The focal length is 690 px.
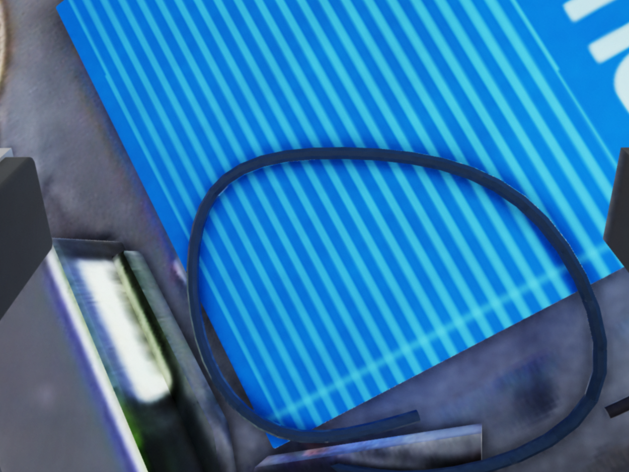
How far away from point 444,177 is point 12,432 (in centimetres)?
15.8

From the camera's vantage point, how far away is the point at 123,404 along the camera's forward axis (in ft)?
0.695

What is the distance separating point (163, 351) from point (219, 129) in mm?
80

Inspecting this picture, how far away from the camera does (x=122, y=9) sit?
24.1cm

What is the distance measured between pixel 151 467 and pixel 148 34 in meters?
0.143

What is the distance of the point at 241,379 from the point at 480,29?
0.133 m

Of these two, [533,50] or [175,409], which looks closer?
[533,50]

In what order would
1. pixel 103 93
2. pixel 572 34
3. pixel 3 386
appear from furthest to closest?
pixel 103 93 → pixel 3 386 → pixel 572 34

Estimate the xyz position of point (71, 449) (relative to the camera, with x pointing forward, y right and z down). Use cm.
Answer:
(21.4, -7.6, 6.7)

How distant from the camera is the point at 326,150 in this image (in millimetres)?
212

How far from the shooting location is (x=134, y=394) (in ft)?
0.722

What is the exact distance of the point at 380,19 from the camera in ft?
0.697

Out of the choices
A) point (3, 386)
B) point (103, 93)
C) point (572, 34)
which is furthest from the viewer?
point (103, 93)

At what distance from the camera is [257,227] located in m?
0.225

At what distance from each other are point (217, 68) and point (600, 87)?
0.391ft

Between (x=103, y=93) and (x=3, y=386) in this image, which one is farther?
(x=103, y=93)

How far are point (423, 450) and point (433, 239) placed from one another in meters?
0.067

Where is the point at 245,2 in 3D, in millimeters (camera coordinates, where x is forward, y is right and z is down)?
(227, -23, -77)

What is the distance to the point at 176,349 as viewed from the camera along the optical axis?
244mm

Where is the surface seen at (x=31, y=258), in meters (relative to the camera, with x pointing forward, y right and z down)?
(0.080, -0.033, 0.003)

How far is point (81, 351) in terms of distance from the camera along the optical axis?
215 millimetres

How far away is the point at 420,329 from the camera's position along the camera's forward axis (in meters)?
0.208
